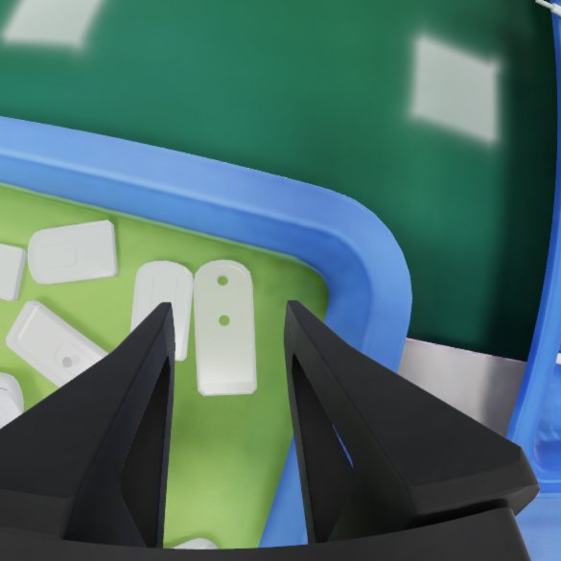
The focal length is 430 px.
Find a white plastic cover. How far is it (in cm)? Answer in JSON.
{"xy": [222, 358], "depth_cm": 15.0}
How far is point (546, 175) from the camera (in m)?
0.209
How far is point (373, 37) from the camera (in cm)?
21.6
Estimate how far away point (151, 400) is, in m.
0.100
